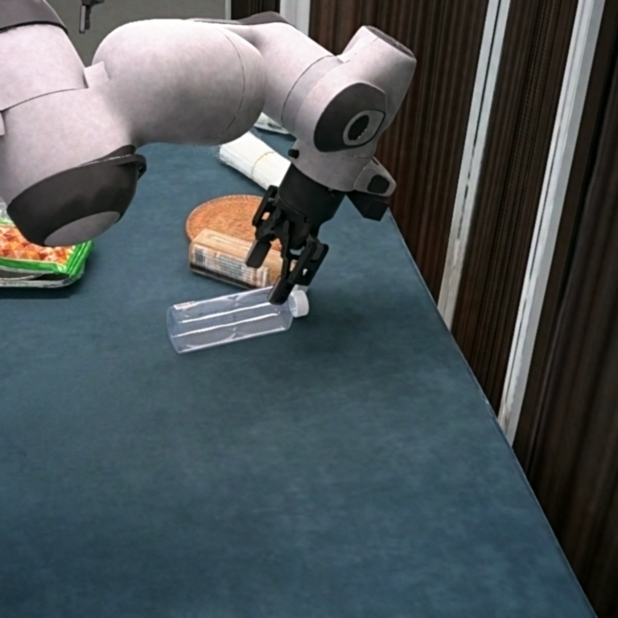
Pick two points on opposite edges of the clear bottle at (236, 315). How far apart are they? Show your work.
Real size ≈ 16.1 cm
Edge pixels: (168, 331), (295, 303)
Apparent size = sqrt((295 - 168)^2 + (331 - 303)^2) = 130 px
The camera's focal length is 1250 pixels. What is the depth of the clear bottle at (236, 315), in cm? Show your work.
Depth = focal length * real size / apparent size = 1250 * 16.1 / 130 = 154.8 cm
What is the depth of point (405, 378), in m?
1.523
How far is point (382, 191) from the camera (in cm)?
148.4
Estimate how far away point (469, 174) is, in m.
1.865
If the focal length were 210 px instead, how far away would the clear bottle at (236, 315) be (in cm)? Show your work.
Depth = focal length * real size / apparent size = 210 * 16.1 / 130 = 26.0 cm
